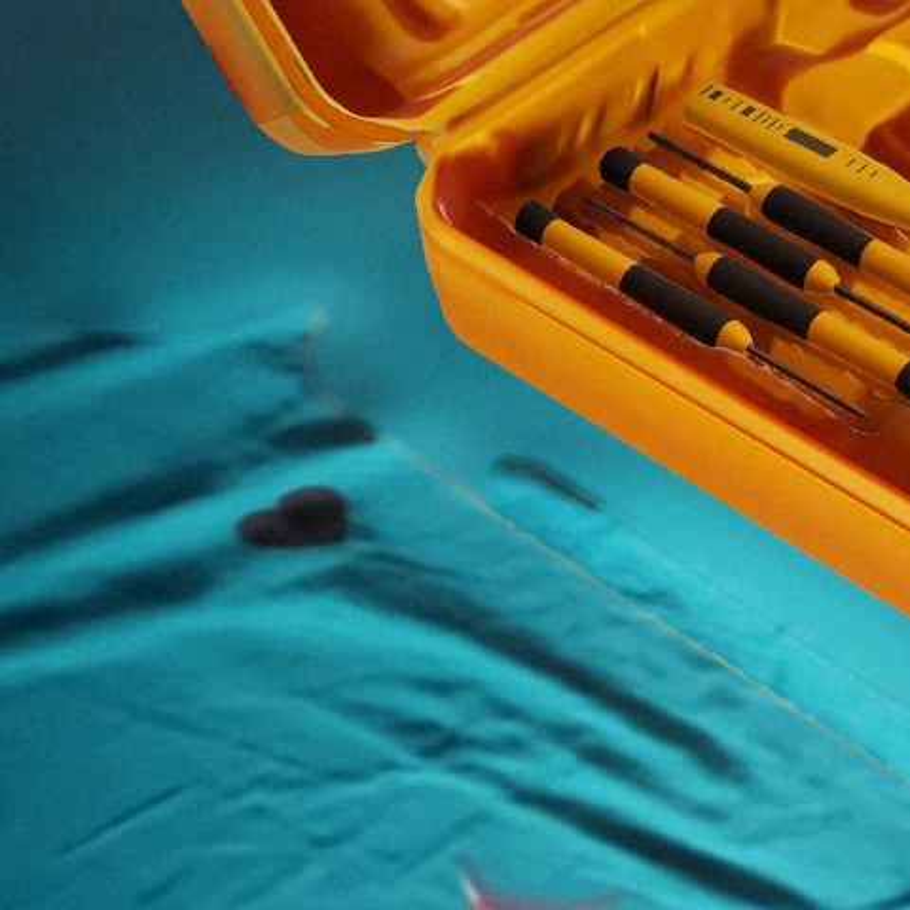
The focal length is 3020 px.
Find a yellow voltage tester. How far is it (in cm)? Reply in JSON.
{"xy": [721, 110], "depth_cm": 86.2}
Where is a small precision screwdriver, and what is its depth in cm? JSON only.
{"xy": [761, 296], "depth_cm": 80.8}
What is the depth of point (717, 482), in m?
0.762
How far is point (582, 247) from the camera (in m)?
0.824
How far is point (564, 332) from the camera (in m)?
0.768
